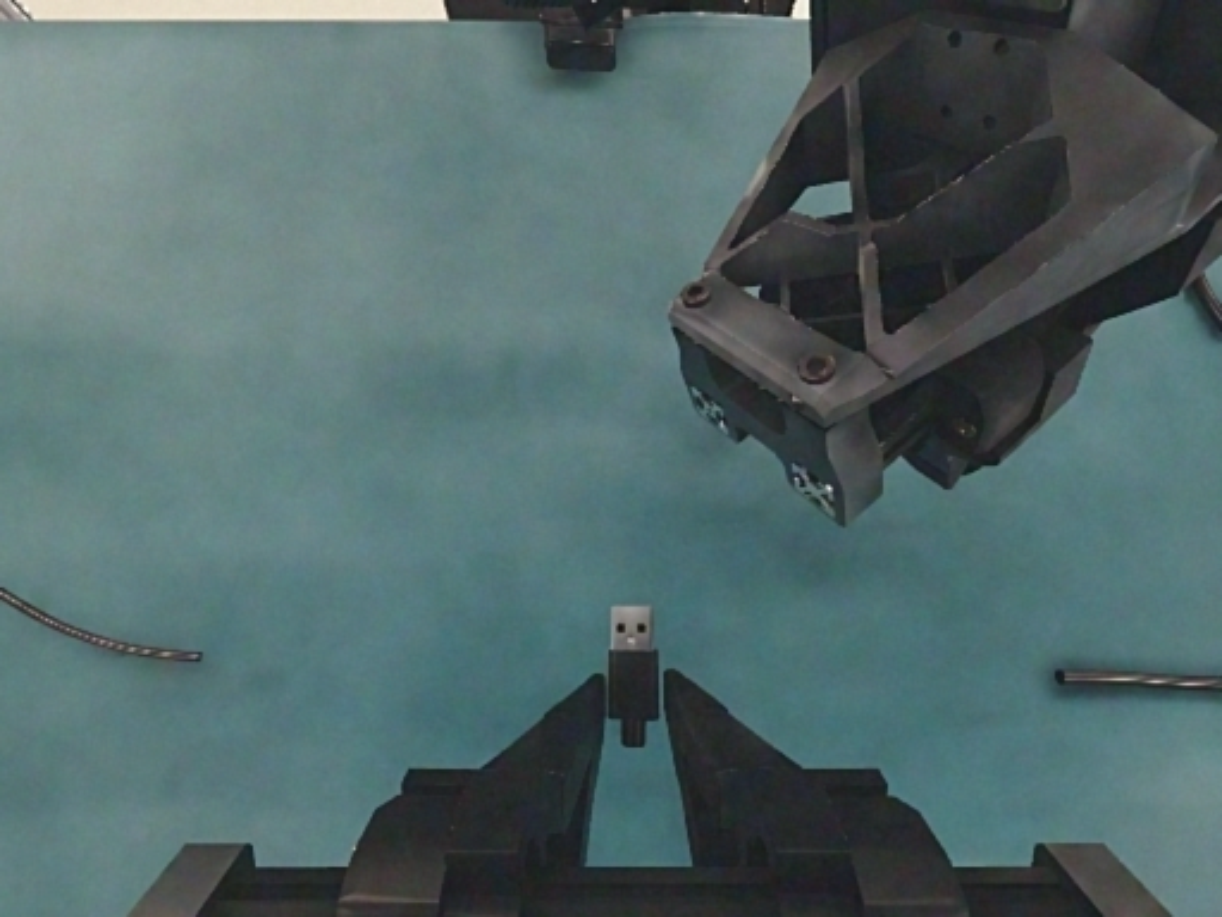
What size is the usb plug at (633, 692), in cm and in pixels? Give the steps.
True size ≈ 3.7 cm
Endpoints: (633, 606), (633, 747)
Size in pixels = 747 - 606 = 141 px
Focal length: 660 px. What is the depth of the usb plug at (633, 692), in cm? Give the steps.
Depth = focal length * true size / size in pixels = 660 * 3.7 / 141 = 17.3 cm
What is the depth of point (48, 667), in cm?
24.5
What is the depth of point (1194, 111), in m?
0.11
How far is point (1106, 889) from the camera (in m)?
0.10
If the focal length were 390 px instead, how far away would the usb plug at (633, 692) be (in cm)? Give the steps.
Depth = focal length * true size / size in pixels = 390 * 3.7 / 141 = 10.2 cm
